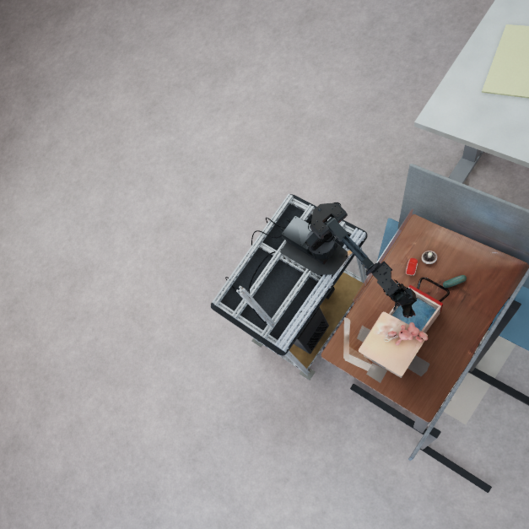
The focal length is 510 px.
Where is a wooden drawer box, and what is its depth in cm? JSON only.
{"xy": [388, 359], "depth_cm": 158.0}
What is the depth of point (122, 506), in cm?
255.7
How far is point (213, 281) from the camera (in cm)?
275.0
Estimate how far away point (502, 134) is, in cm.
172.7
